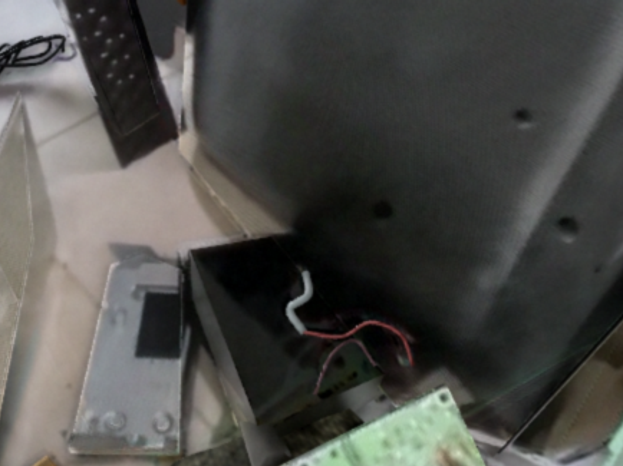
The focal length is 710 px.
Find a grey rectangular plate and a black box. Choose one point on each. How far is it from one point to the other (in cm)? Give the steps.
Grey rectangular plate: pixel (129, 321), depth ≈ 59.9 cm
Black box: pixel (279, 339), depth ≈ 54.6 cm
Offset across the image ≈ 12.9 cm
Depth offset = 59.9 − 54.6 = 5.3 cm
Distance = √(offset across the image² + depth offset²) = √(12.9² + 5.3²) = 13.9 cm
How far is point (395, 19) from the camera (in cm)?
40.6
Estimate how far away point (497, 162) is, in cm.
38.9
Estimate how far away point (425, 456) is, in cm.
35.4
